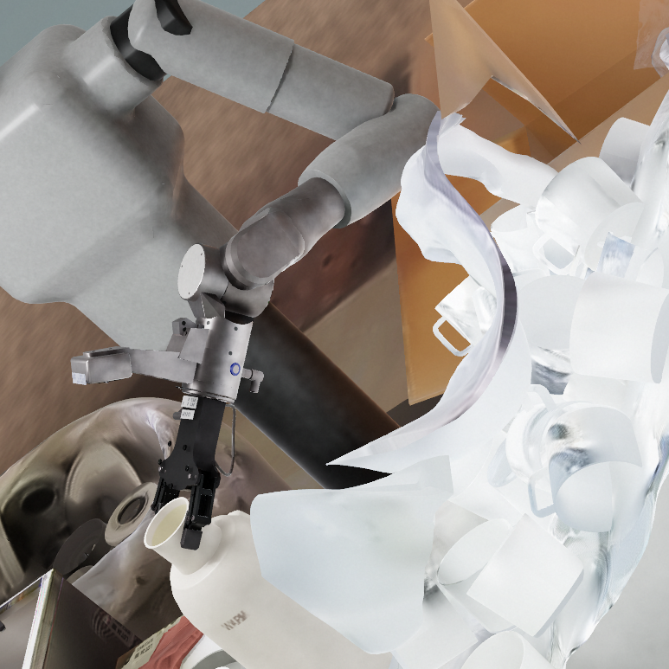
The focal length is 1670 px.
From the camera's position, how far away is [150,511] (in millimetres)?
2533

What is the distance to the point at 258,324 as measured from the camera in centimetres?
207.2

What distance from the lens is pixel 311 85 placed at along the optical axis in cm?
186.0

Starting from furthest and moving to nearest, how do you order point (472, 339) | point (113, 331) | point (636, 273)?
point (113, 331) → point (472, 339) → point (636, 273)

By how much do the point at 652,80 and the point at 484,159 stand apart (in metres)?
0.754

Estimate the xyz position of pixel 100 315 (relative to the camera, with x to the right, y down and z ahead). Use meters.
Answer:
(-0.282, -0.023, 2.018)

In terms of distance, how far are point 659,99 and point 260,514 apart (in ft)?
2.159

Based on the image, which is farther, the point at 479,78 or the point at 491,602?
the point at 479,78

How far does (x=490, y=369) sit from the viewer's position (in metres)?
1.251

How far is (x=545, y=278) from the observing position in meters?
1.558

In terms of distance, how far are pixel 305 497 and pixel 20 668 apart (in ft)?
3.354

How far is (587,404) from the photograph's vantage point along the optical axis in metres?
1.533

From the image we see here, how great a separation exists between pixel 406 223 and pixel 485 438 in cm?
27.0

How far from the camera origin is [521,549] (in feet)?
4.852

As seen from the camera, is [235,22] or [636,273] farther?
[235,22]

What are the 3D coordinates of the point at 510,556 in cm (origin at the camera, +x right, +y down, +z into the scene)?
(15.5, 19.6, 147.6)

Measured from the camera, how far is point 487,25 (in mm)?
2335

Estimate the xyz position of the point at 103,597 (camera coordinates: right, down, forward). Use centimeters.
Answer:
(-33.9, 38.6, 246.1)

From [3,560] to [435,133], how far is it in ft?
5.700

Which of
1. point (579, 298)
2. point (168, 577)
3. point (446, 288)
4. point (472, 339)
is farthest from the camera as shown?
point (168, 577)

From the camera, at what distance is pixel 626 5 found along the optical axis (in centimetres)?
232.2

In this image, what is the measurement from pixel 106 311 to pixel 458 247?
664mm
